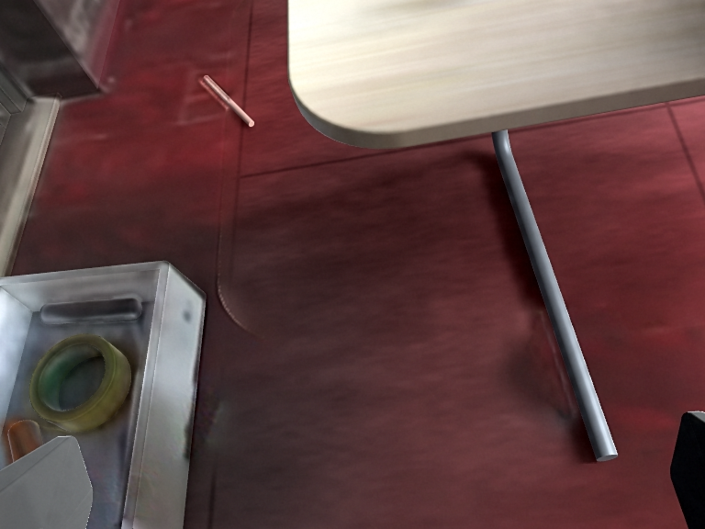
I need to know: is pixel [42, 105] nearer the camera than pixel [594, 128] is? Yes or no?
No
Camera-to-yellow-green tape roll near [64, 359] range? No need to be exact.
32in
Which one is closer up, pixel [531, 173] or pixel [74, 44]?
Pixel [531, 173]
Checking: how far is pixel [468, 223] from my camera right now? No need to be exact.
33in
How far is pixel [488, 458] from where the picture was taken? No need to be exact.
27in
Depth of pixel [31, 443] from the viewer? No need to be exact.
30in
